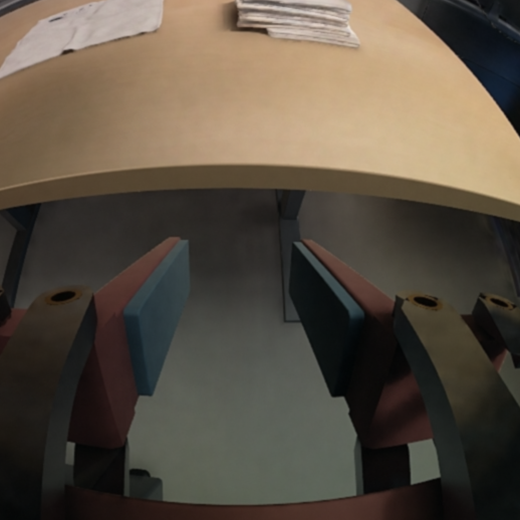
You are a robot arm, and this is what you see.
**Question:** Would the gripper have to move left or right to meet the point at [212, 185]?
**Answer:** left

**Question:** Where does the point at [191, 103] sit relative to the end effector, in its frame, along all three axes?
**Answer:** left by 43 millimeters, up by 106 millimeters, forward by 194 millimeters

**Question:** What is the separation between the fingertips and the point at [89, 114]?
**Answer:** 266 millimeters

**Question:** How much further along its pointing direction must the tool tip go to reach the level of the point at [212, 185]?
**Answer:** 158 millimeters

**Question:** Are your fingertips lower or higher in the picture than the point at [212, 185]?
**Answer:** lower

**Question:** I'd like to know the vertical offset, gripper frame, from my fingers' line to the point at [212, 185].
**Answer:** up by 25 millimeters

